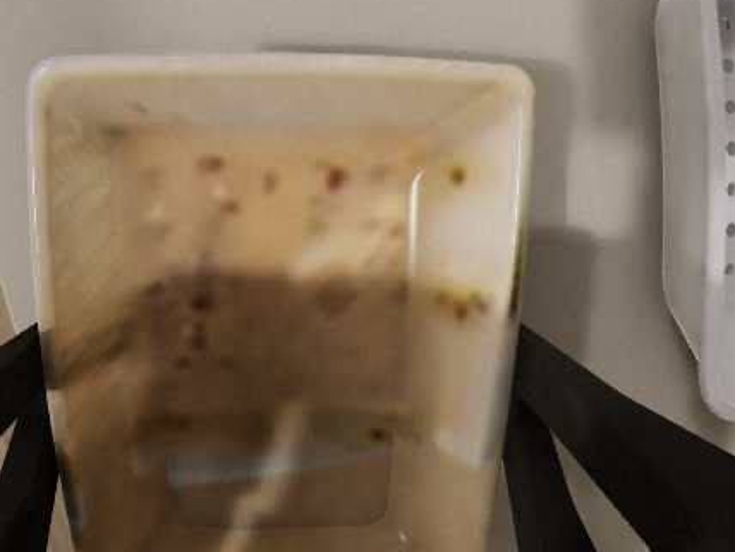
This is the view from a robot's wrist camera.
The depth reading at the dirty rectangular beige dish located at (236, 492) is 12.8 centimetres.
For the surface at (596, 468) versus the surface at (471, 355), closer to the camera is the surface at (596, 468).
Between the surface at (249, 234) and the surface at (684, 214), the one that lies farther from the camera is the surface at (684, 214).
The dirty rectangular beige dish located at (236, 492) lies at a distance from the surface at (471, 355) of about 5.8 centimetres.
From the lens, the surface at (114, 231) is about 10.6 centimetres away.
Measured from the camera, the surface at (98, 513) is 10.9 centimetres away.
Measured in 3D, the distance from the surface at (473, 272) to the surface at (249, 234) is 4.1 centimetres.
